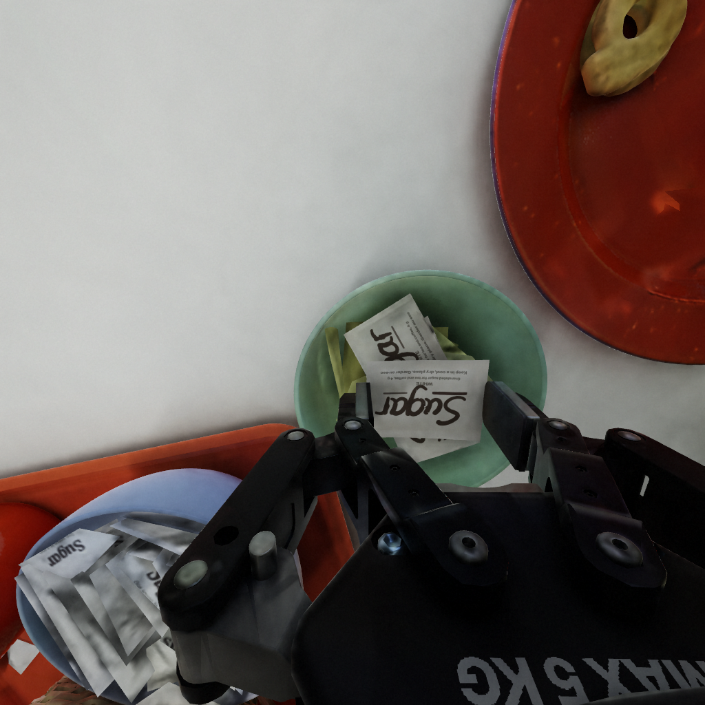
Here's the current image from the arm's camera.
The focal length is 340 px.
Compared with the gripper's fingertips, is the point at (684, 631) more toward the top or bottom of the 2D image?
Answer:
Bottom.
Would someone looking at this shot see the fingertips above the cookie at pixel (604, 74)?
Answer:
No.
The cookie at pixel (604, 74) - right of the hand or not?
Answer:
Yes.
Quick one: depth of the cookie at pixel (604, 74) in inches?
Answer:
5.9
